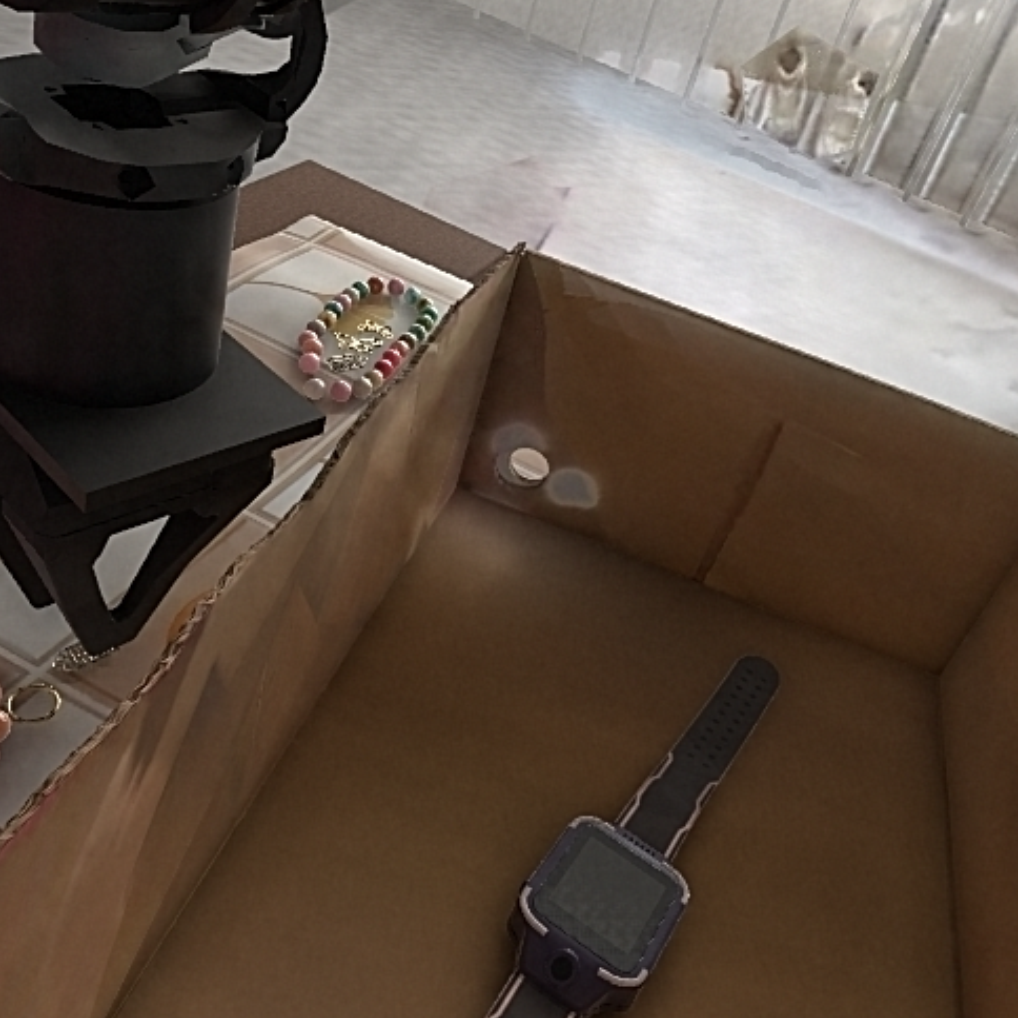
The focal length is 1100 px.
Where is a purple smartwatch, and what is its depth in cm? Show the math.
Position in the image: (617, 888)
Opposite edges: (513, 907), (645, 980)
Apparent size = sqrt((645 - 513)^2 + (980 - 907)^2) = 151 px
True size ≈ 4.0 cm
Depth = focal length * true size / apparent size = 1100 * 4.0 / 151 = 29.1 cm
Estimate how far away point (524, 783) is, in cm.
35.2
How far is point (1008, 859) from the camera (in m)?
0.344
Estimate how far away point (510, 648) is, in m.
0.399
